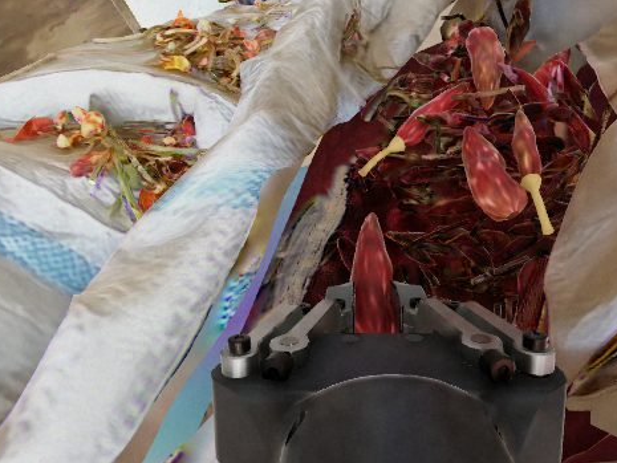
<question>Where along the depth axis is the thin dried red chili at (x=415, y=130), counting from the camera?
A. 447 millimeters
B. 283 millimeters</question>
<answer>B.</answer>
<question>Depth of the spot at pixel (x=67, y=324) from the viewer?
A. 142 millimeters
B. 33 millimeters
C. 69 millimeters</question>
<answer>A.</answer>
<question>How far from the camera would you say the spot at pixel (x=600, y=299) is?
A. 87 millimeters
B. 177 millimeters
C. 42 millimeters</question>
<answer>B.</answer>
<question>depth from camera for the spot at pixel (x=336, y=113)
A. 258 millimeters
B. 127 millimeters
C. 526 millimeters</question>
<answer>A.</answer>
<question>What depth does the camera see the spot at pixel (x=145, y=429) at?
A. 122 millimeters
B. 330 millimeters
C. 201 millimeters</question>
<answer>C.</answer>
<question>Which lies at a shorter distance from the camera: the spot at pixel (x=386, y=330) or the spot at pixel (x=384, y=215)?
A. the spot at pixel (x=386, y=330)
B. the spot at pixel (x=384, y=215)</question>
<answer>A.</answer>
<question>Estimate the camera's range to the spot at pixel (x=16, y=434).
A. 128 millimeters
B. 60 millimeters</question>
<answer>A.</answer>
